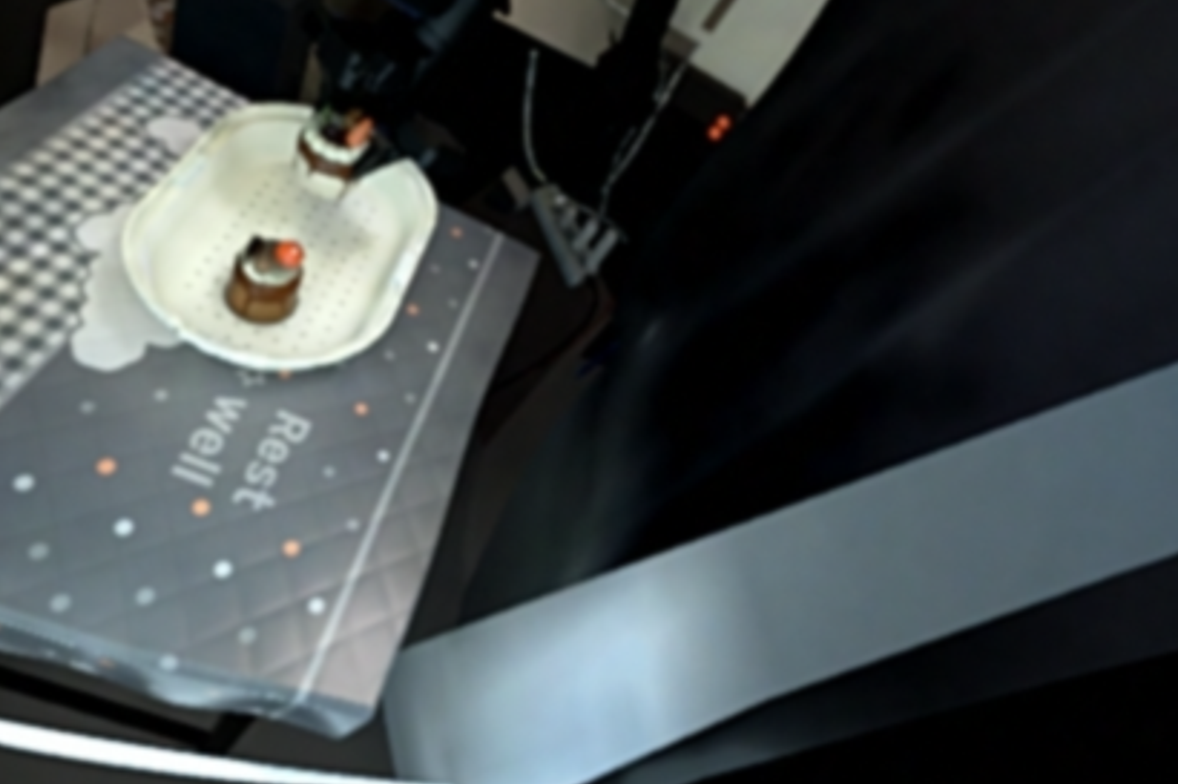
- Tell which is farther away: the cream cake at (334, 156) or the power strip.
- The power strip
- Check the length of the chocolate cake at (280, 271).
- Around 3.0 inches
